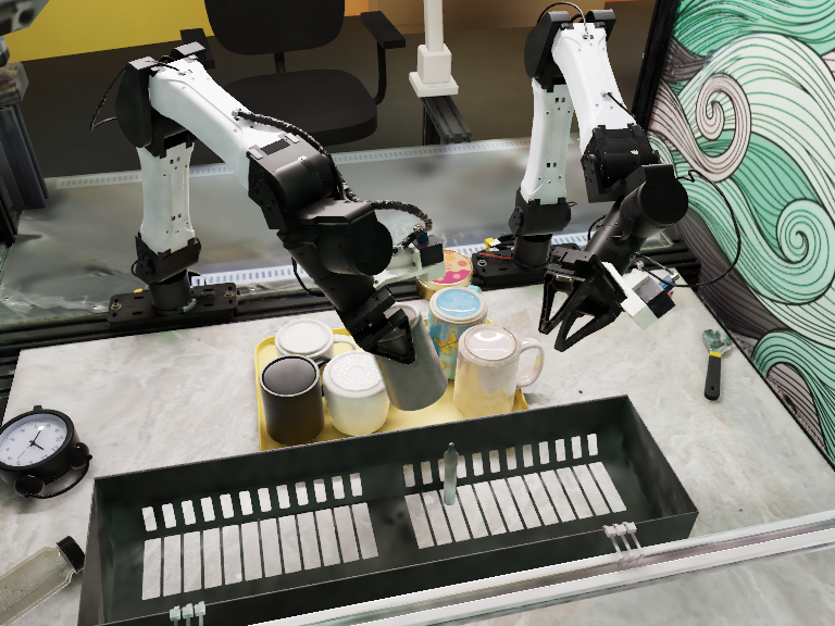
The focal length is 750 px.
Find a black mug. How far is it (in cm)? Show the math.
Position in the image: (301, 416)
Edge pixels: (262, 398), (322, 401)
Span in pixels = sqrt((322 - 262)^2 + (401 - 398)^2) = 60 px
True span: about 8.1 cm
Distance from the camera = focal length * true span / span in pixels = 750 * 8.1 / 60 = 101.2 cm
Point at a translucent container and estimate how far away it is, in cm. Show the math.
Position in the image: (17, 600)
Edge pixels: (15, 565), (41, 602)
Span in pixels = sqrt((41 - 15)^2 + (602 - 565)^2) = 45 px
True span: about 5.0 cm
Distance from the camera = focal length * true span / span in pixels = 750 * 5.0 / 45 = 83.3 cm
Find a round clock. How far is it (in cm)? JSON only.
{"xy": [30, 467], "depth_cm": 94.0}
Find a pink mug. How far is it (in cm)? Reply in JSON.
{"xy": [482, 383], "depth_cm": 101.2}
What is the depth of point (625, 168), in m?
0.91
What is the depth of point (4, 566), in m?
0.88
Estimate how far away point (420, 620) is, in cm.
44.7
